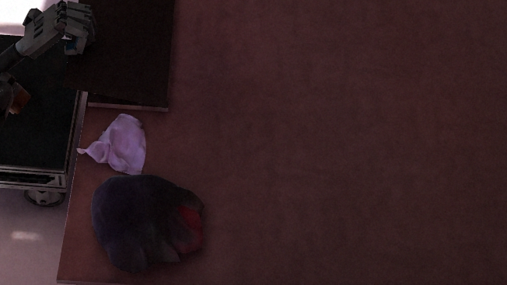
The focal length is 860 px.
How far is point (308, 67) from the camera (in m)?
2.301
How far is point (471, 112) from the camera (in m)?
2.222
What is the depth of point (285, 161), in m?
2.108
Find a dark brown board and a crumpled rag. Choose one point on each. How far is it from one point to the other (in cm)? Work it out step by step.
Dark brown board: pixel (96, 100), depth ≈ 218.6 cm
Crumpled rag: pixel (128, 147), depth ≈ 210.3 cm
Gap in the image plane ≈ 13.9 cm
Depth gap = 218.6 − 210.3 = 8.3 cm
Distance = √(gap in the image plane² + depth gap²) = √(13.9² + 8.3²) = 16.2 cm
